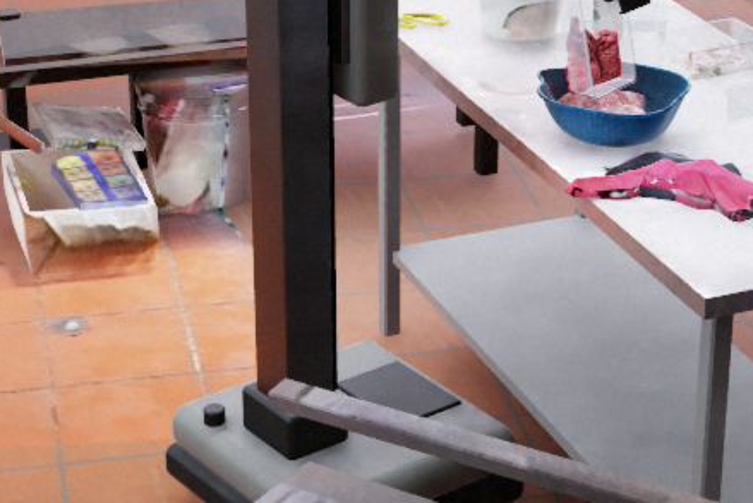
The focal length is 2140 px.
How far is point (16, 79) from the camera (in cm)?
489.3
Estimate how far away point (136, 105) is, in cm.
532.2
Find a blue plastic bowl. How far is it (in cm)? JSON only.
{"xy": [661, 84], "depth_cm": 374.5}
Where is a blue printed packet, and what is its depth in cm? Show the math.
Location: (114, 186)
Edges: (60, 183), (133, 175)
Size in the image = sqrt((133 - 60)^2 + (183 - 175)^2) = 73 px
Actual size ≈ 16.9 cm
Depth = focal length * actual size / size in the image = 2140 * 16.9 / 73 = 495.4 cm
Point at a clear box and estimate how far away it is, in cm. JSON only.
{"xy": [589, 9], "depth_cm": 371.2}
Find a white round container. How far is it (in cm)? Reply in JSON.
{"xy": [527, 12], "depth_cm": 403.4}
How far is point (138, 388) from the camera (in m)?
4.375
